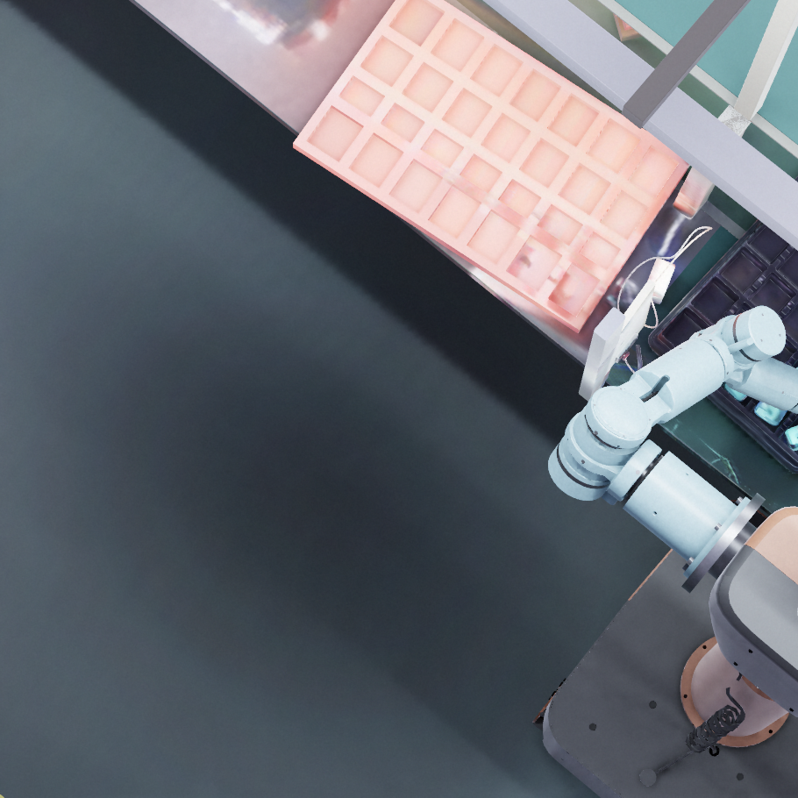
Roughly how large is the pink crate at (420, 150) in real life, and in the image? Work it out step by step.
Physical size ≈ 53.8 cm
Edges: (351, 62), (635, 247)
Size in pixels = sqrt((635 - 351)^2 + (247 - 62)^2) = 339 px
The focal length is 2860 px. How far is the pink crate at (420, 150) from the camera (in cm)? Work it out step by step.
Distance from the camera = focal length * physical size / size in pixels = 2860 * 53.8 / 339 = 453.9 cm
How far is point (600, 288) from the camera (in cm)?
446.6
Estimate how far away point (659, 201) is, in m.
4.509
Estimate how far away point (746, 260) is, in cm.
449.1
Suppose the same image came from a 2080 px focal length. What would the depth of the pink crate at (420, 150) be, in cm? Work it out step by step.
Distance from the camera = focal length * physical size / size in pixels = 2080 * 53.8 / 339 = 330.1 cm
